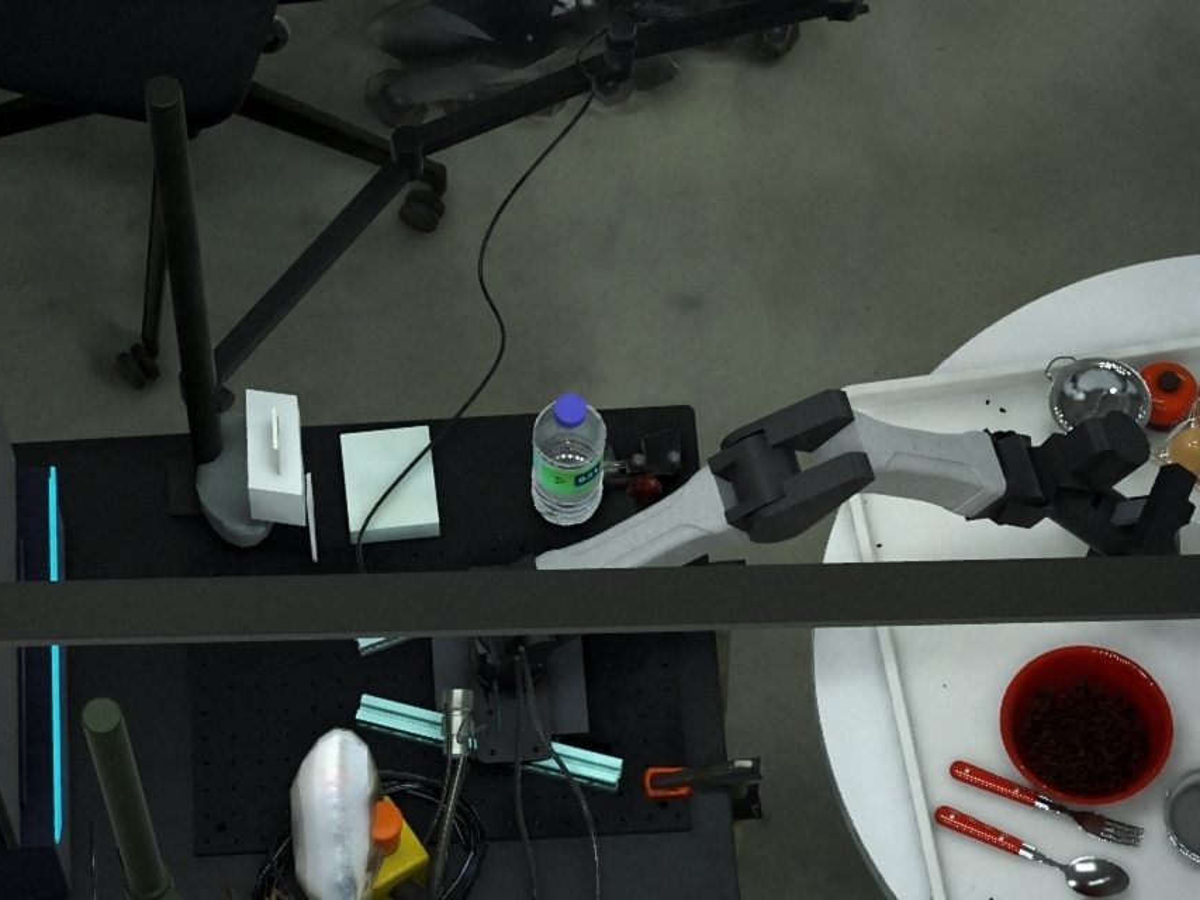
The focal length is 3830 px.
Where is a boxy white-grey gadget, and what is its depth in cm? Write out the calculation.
Position in the image: (267, 483)
Edge pixels: (251, 389), (251, 545)
Size in the image = 545 − 389 = 156 px
Actual size ≈ 14.8 cm
Depth = focal length × actual size ÷ size in the image = 3830 × 14.8 ÷ 156 = 363.4 cm
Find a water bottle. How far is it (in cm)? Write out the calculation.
Position in the image: (580, 485)
Edge pixels: (533, 462), (601, 466)
Size in the image = √((601 − 533)² + (466 − 462)²) = 68 px
Actual size ≈ 6.4 cm
Depth = focal length × actual size ÷ size in the image = 3830 × 6.4 ÷ 68 = 360.5 cm
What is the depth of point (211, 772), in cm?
354.7
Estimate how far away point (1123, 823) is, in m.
3.615
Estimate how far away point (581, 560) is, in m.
3.418
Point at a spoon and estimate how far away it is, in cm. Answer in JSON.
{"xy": [1109, 876], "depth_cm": 358.4}
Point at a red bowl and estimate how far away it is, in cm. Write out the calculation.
Position in the image: (1064, 672)
Edge pixels: (1000, 724), (1173, 724)
Size in the image = 1173 − 1000 = 173 px
Actual size ≈ 16.3 cm
Depth = focal length × actual size ÷ size in the image = 3830 × 16.3 ÷ 173 = 360.9 cm
